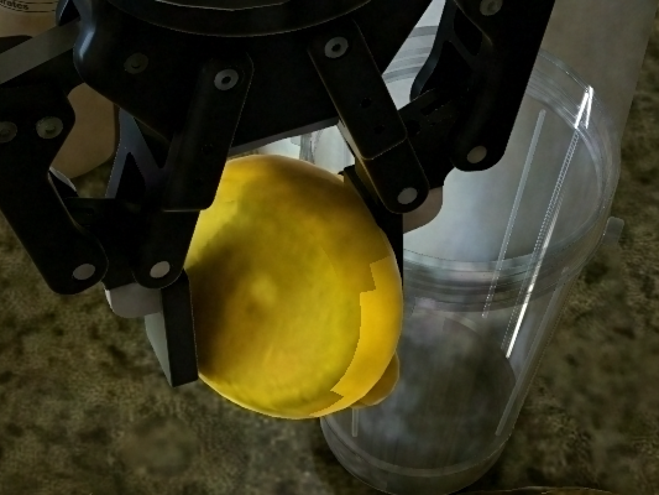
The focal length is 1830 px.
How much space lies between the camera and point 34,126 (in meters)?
0.381

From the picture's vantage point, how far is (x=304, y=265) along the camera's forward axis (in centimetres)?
43.8

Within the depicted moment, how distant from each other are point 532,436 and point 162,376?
0.141 metres

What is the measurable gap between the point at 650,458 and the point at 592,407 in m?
0.030

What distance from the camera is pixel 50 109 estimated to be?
380mm

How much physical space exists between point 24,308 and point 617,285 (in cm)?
23.5

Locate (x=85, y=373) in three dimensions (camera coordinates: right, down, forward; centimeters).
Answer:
(-9.2, 4.7, 69.3)

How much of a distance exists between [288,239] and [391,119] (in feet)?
0.146

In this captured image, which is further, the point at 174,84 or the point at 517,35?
the point at 517,35

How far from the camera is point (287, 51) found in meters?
0.396

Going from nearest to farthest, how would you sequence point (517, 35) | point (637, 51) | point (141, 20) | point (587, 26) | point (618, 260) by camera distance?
point (141, 20), point (517, 35), point (587, 26), point (637, 51), point (618, 260)

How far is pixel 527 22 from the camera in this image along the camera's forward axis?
1.368 ft

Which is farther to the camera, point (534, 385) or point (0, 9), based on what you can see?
point (534, 385)

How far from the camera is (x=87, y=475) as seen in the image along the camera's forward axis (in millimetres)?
666

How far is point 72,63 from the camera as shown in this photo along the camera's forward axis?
0.386 metres

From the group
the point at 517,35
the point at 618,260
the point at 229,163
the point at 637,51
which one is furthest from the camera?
the point at 618,260

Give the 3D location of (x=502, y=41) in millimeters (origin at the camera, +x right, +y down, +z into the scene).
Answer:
(39, -47, 418)

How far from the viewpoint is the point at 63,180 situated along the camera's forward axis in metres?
0.425

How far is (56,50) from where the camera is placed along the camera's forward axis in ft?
1.262

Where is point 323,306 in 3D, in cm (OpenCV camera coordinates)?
(-0.1, 1.4, 43.7)

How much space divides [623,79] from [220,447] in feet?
0.658

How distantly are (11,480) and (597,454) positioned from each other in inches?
8.51
